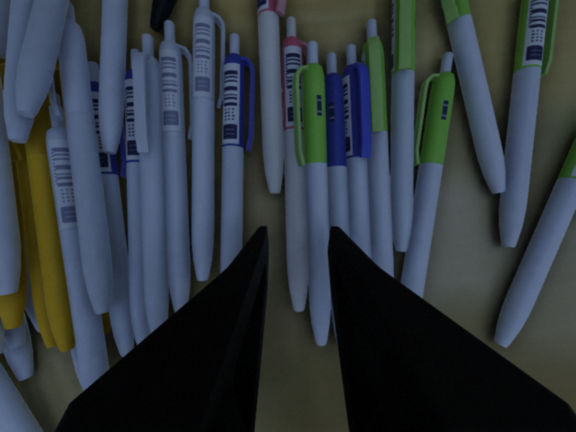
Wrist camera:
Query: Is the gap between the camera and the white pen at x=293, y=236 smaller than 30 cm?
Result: Yes.
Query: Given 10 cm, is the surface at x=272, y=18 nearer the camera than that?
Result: No.
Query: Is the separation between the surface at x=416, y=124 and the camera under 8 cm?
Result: No.
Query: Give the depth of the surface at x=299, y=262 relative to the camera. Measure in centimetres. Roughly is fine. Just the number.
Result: 13
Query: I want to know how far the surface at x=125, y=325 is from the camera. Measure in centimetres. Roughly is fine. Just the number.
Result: 13
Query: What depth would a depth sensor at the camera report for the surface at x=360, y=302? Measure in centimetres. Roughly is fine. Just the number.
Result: 7
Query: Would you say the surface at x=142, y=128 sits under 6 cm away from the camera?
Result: No.
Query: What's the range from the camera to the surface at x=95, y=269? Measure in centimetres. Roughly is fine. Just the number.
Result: 11
